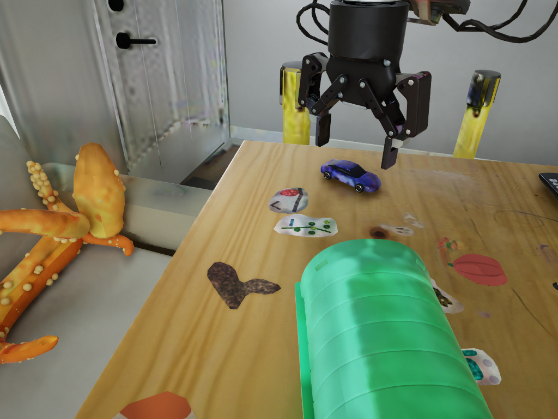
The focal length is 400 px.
How far is the surface at [424, 106] from where the picture was taken? Report lengths in cm. Tell me briefly.
Roughly 39.5 cm from the viewpoint.

When you look at this picture and think about how far things are from the camera, which would you say is nearer, the orange octopus at pixel [91, 195] or the toy car at pixel [354, 178]? Tell me briefly.
The toy car is nearer.

Estimate the distance that separates the orange octopus at pixel [91, 195] and the surface at [51, 271]. Report lengths in cm. Tell me briefly.
Just about 23.4 cm.

I'd like the distance from the camera to the surface at [253, 159]. Report lengths in cm. Tell me briefly.
Its depth is about 54.6 cm.

what is distance of the surface at [390, 311] to the camera
Report lengths in cm. Tell me briefly.
17.8 cm or so.

how far is it the surface at [468, 374] to the toy car at pixel [354, 178]
Report lengths in cm. Tell me briefly.
Roughly 32.9 cm.

